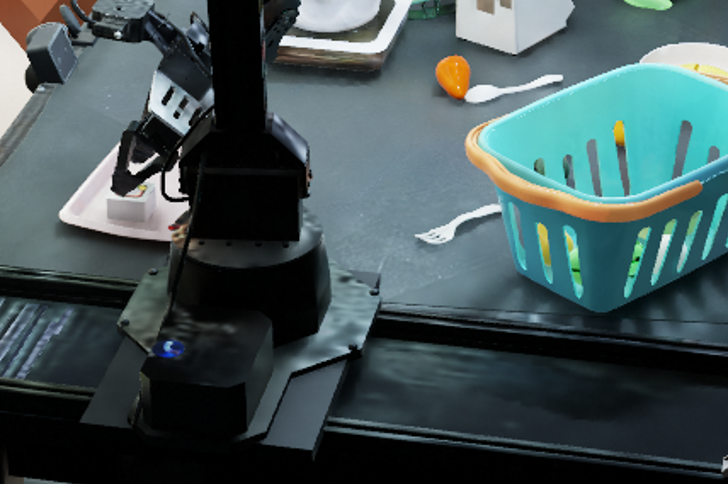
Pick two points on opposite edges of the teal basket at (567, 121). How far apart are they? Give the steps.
Real size: about 19.6 cm
Edge pixels: (598, 74), (686, 273)
Size in pixels = sqrt((686 - 598)^2 + (273 - 74)^2) = 218 px
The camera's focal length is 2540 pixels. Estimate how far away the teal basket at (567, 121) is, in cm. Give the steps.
Distance from the camera = focal length * real size / size in pixels = 2540 * 19.6 / 218 = 228.4 cm
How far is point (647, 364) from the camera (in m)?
2.050
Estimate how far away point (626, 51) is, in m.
2.577
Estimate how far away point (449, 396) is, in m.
2.026
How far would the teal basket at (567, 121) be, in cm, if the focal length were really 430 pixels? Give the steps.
Distance from the camera = focal length * real size / size in pixels = 430 * 19.6 / 218 = 38.7 cm
